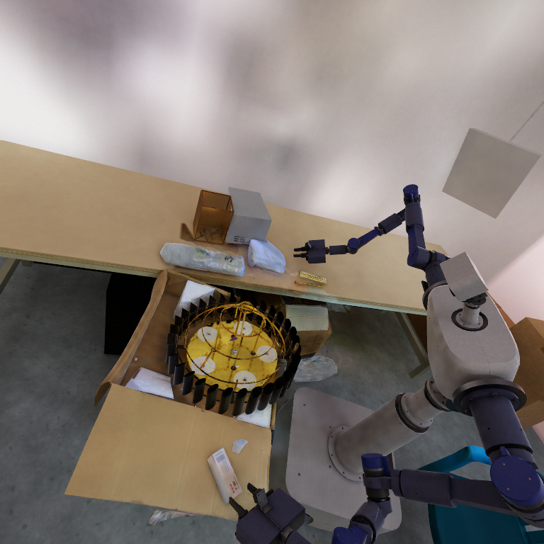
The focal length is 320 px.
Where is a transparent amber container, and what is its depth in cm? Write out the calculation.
Pixel: (207, 227)
Endpoints: (207, 242), (219, 193)
Span in pixels = sqrt((219 - 207)**2 + (242 - 193)**2) = 50 px
Real span ~ 23.9 cm
Distance = focal length * real span / span in pixels = 320 * 23.9 / 50 = 153.0 cm
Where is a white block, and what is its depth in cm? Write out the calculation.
Pixel: (151, 381)
Endpoints: (131, 376), (171, 388)
Span in pixels = sqrt((171 - 131)**2 + (388 - 376)**2) = 42 px
Real span ~ 13.3 cm
Distance = focal length * real span / span in pixels = 320 * 13.3 / 42 = 101.3 cm
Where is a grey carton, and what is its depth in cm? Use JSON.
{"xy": [251, 217], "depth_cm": 150.2}
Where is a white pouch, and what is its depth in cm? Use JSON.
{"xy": [268, 251], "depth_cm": 157.8}
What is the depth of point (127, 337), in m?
1.752
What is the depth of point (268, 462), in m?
0.990
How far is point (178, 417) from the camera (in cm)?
94.3
